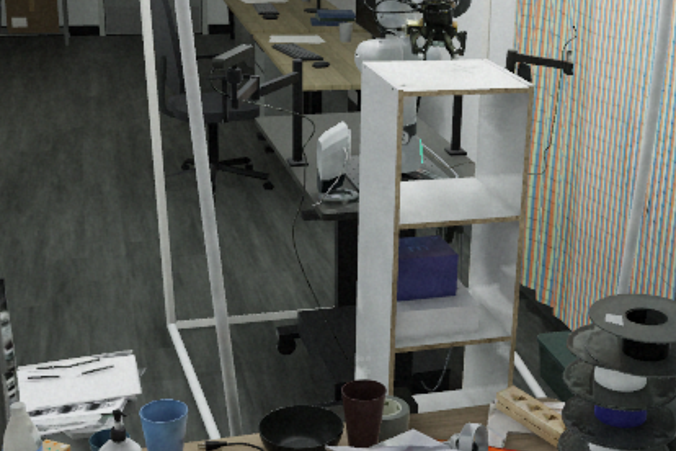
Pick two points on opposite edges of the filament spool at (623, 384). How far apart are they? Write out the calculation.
True size ≈ 18.3 cm
Edge pixels: (566, 346), (656, 406)
Apparent size = sqrt((656 - 566)^2 + (406 - 346)^2) = 108 px
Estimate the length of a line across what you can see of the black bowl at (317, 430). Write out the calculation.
True size ≈ 16.3 cm
Edge pixels: (260, 434), (341, 434)
Apparent size = 341 - 260 = 81 px
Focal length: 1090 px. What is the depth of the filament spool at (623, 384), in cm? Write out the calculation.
Depth = focal length * true size / apparent size = 1090 * 18.3 / 108 = 184.7 cm
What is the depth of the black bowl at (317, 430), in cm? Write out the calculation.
Depth = focal length * true size / apparent size = 1090 * 16.3 / 81 = 219.3 cm
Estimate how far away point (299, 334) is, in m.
4.065
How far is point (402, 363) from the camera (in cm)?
351.8
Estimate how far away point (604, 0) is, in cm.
373.8
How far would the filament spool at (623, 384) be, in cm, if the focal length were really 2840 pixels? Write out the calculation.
Depth = focal length * true size / apparent size = 2840 * 18.3 / 108 = 481.2 cm
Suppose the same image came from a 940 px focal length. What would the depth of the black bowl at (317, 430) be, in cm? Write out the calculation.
Depth = focal length * true size / apparent size = 940 * 16.3 / 81 = 189.2 cm
